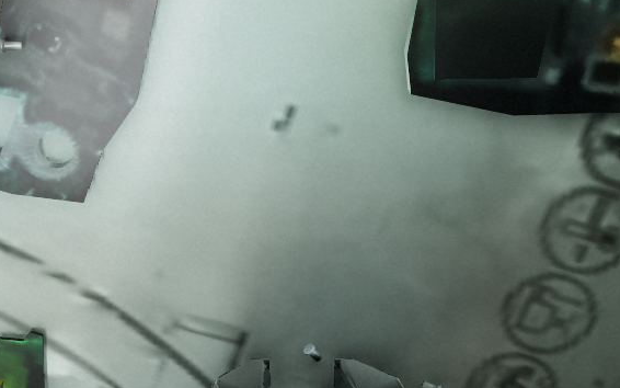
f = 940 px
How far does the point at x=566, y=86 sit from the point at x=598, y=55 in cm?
0.7 cm
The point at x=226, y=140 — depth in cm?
16.5 cm
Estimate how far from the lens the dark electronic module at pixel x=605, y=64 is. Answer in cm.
15.8 cm
